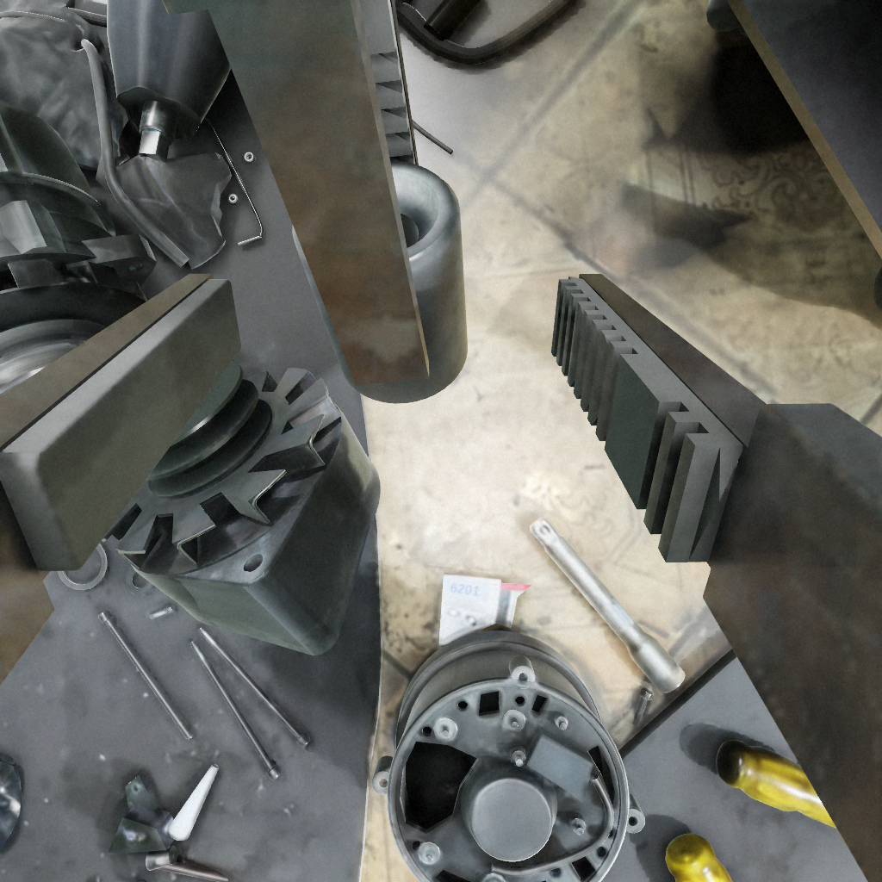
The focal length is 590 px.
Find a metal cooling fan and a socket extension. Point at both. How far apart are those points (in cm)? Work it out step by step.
Metal cooling fan: pixel (310, 408), depth ≈ 30.9 cm
Socket extension: pixel (596, 593), depth ≈ 38.2 cm
Offset in the image plane ≈ 20.4 cm
Depth offset = 38.2 - 30.9 = 7.3 cm
Total distance = √(offset in the image plane² + depth offset²) = √(20.4² + 7.3²) = 21.7 cm
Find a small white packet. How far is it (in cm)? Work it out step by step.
Pixel: (496, 604)
Edges: (441, 609), (513, 617)
Size in the image = √((513 - 441)² + (617 - 609)²) = 72 px
True size ≈ 4.8 cm
Depth = focal length × true size / size in the image = 590 × 4.8 / 72 = 39.3 cm
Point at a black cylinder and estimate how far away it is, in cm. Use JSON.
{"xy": [446, 24], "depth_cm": 41.2}
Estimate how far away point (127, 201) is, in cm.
37.9
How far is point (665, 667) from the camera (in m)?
0.373
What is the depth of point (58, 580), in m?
0.412
